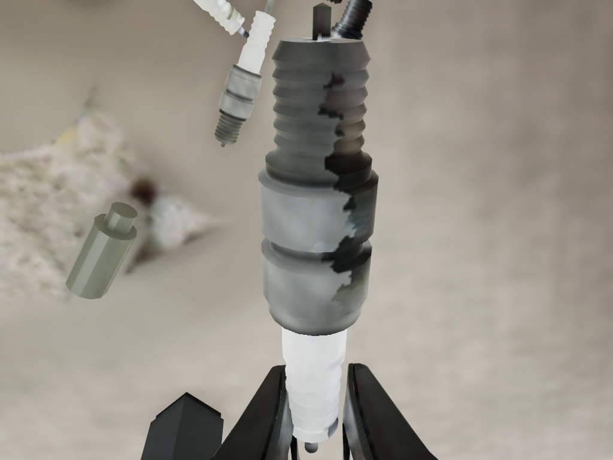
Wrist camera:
The small socket closer than 20 inches to the fingertips?
a. Yes
b. No
Answer: a
